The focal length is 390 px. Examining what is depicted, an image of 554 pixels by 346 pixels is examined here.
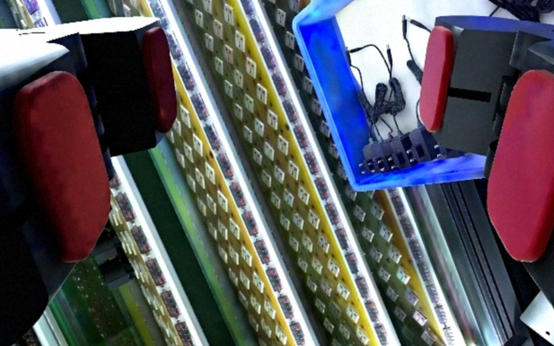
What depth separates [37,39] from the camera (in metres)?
0.092

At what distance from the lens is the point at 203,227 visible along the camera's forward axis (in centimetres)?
120.5

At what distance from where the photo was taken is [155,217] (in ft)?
3.776

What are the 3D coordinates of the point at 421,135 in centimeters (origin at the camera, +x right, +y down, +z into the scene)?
(29.6, -7.7, 78.8)

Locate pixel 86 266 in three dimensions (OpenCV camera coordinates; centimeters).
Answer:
(-50.2, 24.8, 105.3)

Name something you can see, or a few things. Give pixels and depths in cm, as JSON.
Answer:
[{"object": "dark grey adapter", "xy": [390, 163], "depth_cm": 87.3}]

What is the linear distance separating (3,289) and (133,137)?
76mm

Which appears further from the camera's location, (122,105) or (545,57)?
(122,105)

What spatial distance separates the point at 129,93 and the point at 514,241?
12.1cm

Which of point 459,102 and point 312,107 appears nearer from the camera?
point 459,102

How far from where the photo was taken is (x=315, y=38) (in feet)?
3.043

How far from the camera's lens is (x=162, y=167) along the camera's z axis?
46.54 inches

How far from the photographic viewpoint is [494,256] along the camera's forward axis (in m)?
1.109

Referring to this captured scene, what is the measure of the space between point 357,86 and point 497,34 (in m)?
0.880

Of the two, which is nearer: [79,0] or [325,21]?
[325,21]

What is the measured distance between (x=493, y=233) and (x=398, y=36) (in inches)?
25.56

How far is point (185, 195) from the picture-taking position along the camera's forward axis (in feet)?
3.924

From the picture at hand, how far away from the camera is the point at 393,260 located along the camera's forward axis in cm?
124.2
